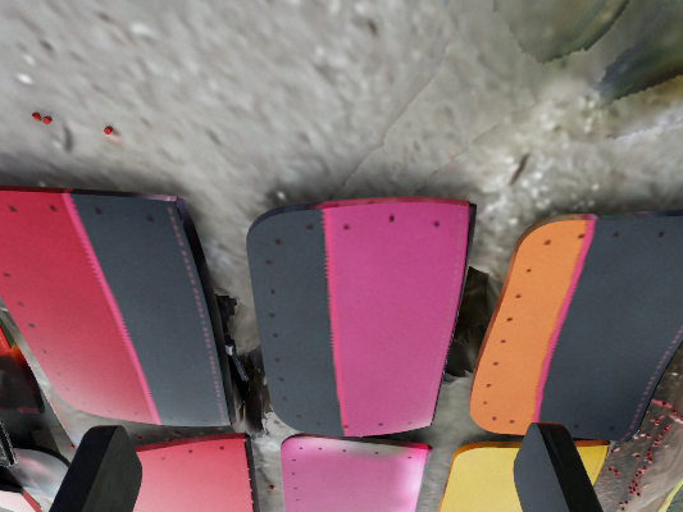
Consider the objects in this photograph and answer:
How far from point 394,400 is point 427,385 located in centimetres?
1.5

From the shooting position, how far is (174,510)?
25.3 cm

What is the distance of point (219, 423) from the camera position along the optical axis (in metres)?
0.208

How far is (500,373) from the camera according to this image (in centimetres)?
19.2

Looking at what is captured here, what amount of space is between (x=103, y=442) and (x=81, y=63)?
3.68 inches

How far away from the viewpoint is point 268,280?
0.519 feet

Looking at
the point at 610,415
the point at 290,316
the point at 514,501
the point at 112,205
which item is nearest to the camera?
the point at 112,205

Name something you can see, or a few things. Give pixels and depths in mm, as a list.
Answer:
- red grey leather panel (153, 344): 174 mm
- flat leather panel (627, 302): 168 mm

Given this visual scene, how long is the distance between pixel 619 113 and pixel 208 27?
0.111 m

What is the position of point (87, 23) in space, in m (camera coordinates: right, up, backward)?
(-0.062, 0.057, -0.119)

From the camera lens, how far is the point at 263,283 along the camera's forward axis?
6.26 inches

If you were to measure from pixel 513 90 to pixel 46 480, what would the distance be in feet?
1.168

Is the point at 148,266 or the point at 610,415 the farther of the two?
the point at 610,415

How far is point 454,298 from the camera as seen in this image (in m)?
0.161

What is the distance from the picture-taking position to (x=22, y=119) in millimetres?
134

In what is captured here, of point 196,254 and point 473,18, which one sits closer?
point 473,18

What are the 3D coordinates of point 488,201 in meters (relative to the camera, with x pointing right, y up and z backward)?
(0.045, 0.017, -0.150)

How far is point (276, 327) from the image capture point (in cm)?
17.3
